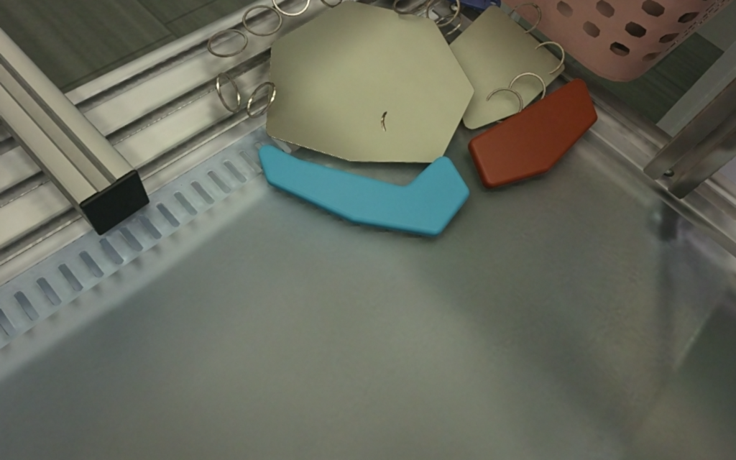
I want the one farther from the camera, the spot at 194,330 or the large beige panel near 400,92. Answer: large beige panel near 400,92
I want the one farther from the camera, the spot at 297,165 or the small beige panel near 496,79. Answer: small beige panel near 496,79
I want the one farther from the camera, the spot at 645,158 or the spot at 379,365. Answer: spot at 645,158
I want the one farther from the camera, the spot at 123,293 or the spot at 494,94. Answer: spot at 494,94
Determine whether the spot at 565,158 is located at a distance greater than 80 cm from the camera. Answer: no
